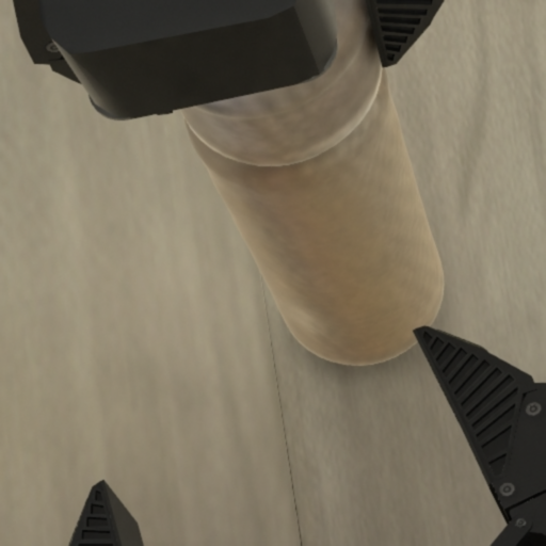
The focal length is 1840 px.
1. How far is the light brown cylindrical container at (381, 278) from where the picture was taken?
25.0 in
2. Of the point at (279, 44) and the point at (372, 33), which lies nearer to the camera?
The point at (279, 44)
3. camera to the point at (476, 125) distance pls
30.1 in
